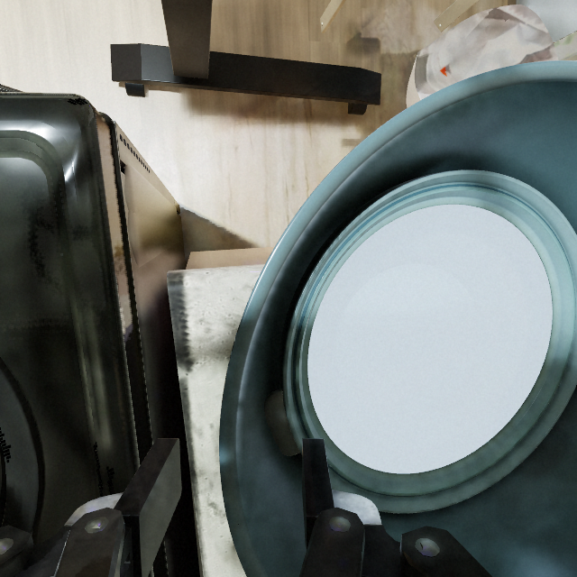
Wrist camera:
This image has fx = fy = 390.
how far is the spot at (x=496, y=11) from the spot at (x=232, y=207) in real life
It comes to 744 mm.

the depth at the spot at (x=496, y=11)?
I'd say 827 mm.

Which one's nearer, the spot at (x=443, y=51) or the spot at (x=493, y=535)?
The nearer one is the spot at (x=493, y=535).

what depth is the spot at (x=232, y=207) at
Roughly 1092 mm.

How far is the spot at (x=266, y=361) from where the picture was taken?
Somewhere near 218 mm.

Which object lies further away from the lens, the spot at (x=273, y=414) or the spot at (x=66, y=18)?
The spot at (x=66, y=18) is deeper.

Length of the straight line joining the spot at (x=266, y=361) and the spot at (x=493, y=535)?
Estimated: 198 mm.

